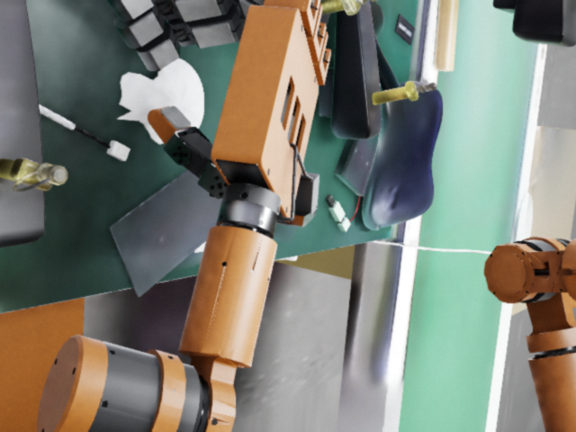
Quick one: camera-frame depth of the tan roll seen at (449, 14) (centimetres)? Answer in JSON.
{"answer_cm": 104.0}
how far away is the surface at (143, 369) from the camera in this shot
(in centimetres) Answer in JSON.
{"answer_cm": 43.4}
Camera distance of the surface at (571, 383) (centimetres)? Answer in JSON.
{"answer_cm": 84.9}
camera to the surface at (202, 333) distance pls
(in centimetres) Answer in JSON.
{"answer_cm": 46.9}
